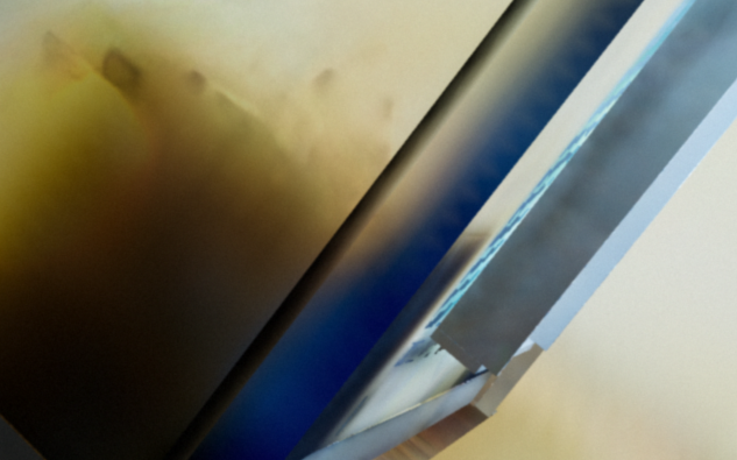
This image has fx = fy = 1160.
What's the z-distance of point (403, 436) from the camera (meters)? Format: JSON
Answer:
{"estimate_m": 3.38}
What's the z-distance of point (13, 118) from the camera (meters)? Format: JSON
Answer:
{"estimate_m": 1.70}
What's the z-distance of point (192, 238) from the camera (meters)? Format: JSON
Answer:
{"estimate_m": 1.60}
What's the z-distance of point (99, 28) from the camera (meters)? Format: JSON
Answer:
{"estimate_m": 1.66}
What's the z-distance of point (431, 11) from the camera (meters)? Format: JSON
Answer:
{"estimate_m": 1.52}
